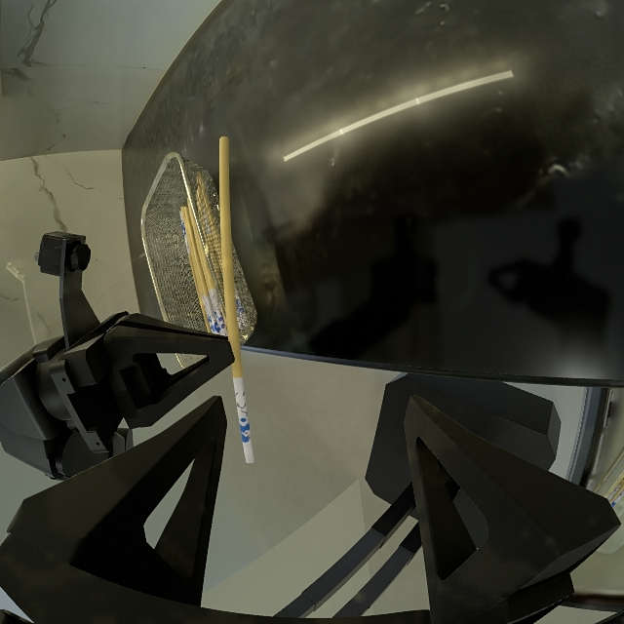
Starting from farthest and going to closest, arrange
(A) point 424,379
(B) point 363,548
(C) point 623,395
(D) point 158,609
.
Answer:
1. (A) point 424,379
2. (B) point 363,548
3. (C) point 623,395
4. (D) point 158,609

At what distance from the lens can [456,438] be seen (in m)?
0.070

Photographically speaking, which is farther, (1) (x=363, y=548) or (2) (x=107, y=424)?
(1) (x=363, y=548)

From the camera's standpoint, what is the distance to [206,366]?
19.1 cm

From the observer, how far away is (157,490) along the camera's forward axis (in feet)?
0.184

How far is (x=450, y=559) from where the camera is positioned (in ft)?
0.222

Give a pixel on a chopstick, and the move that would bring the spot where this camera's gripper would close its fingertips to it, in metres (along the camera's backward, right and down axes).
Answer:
(231,307), offset (-0.081, -0.050, -0.037)

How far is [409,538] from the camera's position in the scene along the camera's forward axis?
0.661 m

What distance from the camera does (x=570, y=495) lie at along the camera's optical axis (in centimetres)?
3.8

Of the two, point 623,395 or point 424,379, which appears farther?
point 424,379

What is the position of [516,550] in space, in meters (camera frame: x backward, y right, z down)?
(-0.037, 0.036, 0.043)

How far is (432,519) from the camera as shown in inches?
3.04

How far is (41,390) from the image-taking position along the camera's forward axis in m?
0.159

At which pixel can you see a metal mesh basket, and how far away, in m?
(186, 183), 0.336 m

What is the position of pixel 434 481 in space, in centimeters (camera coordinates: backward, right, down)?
(-8.6, 3.9, 5.3)

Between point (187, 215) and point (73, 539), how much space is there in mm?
489

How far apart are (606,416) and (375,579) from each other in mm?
615

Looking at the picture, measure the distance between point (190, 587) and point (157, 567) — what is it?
0.080 feet

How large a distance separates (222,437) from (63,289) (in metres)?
0.150
